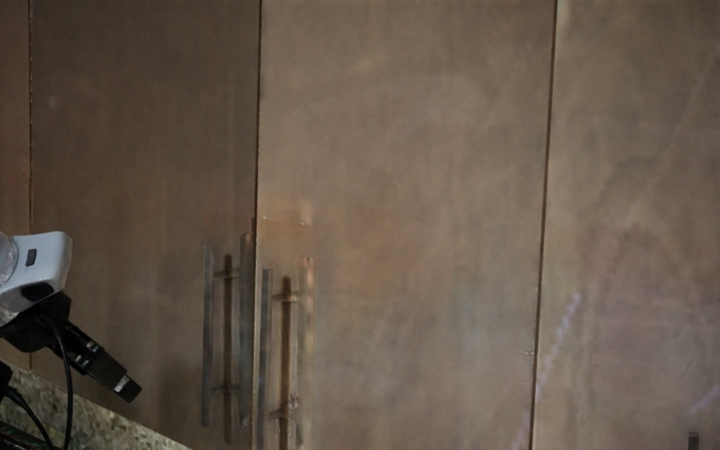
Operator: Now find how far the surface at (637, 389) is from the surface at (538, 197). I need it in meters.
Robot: 0.20
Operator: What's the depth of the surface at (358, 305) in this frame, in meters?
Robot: 2.55
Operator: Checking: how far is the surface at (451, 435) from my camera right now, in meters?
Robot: 2.48
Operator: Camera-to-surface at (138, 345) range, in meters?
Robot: 2.84
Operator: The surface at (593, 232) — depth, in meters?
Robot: 2.29
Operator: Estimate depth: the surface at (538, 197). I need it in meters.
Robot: 2.34
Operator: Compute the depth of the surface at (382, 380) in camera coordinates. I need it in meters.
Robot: 2.54
